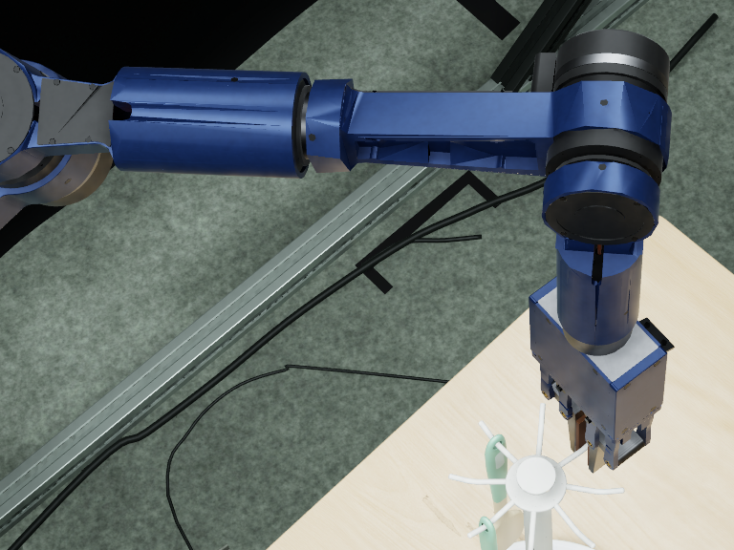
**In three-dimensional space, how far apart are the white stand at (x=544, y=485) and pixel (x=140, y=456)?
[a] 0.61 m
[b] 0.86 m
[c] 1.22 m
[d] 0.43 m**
[c] 1.22 m

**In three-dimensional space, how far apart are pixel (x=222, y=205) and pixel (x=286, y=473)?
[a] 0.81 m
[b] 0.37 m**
[b] 0.37 m

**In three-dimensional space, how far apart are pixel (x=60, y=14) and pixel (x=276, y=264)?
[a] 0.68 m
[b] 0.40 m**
[b] 0.40 m

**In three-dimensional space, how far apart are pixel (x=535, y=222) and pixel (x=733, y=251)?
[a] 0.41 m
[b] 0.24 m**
[b] 0.24 m

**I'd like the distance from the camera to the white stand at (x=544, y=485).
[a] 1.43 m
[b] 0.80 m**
[a] 1.43 m

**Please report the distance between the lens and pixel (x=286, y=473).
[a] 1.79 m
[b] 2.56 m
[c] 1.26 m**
[b] 2.56 m

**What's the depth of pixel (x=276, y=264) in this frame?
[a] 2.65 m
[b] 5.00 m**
[a] 2.65 m

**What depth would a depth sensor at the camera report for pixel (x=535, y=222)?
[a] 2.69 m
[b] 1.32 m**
[a] 2.69 m

